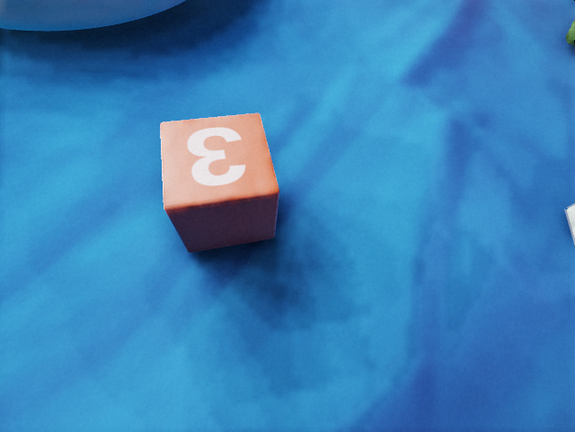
What distance is the point at (412, 417) from the camera at, in centimeters? 8.2 centimetres
Guess how far the point at (82, 331) is from the lens. [centimeters] 8.6 centimetres
If you measured straight from the point at (412, 417) to the point at (67, 89) with a ruler, what would you get, in centimeters? 17.9 centimetres
Camera-to-point at (147, 171) range, in centimeters? 11.5 centimetres
From the camera's point of view, which is nearer: the point at (100, 421) or the point at (420, 169)? The point at (100, 421)
